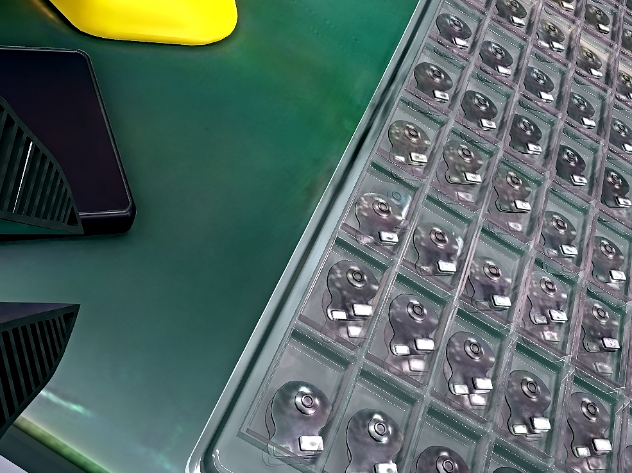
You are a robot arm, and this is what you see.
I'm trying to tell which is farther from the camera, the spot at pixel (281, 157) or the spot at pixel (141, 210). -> The spot at pixel (281, 157)
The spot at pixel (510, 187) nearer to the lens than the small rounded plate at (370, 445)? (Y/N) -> N
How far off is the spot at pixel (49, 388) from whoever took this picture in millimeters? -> 234 millimeters
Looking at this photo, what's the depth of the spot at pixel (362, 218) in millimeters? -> 313 millimeters
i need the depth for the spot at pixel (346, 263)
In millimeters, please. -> 297 millimeters
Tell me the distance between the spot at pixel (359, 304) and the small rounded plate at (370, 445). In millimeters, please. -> 52 millimeters
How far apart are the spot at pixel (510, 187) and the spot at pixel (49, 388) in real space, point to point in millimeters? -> 221 millimeters
